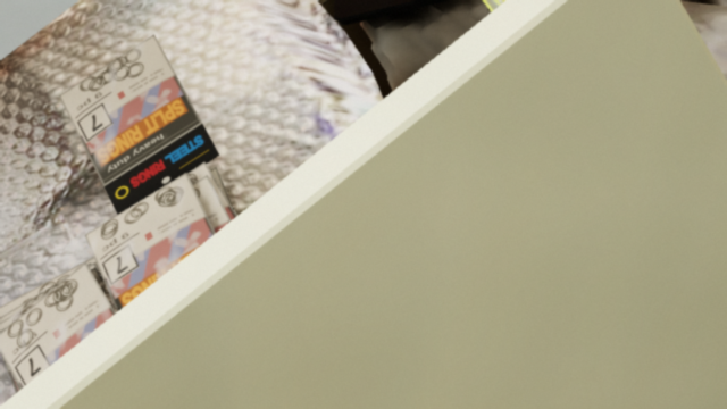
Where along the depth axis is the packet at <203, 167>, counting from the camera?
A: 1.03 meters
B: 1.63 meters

B: 1.63 meters

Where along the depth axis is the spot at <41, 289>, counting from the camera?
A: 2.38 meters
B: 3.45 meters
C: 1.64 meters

C: 1.64 meters

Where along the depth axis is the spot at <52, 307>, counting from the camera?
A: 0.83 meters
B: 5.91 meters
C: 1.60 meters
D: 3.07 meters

C: 1.60 meters

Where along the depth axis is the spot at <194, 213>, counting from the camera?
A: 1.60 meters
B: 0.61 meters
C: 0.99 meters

A: 1.60 meters

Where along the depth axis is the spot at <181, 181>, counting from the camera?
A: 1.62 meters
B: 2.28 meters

A: 1.62 meters

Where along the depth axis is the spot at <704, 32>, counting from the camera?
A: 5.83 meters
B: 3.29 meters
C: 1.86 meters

C: 1.86 meters

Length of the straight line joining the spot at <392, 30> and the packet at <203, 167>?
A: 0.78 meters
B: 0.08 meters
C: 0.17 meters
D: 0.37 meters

D: 0.37 meters

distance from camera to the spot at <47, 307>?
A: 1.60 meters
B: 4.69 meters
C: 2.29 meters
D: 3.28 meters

A: 1.60 meters

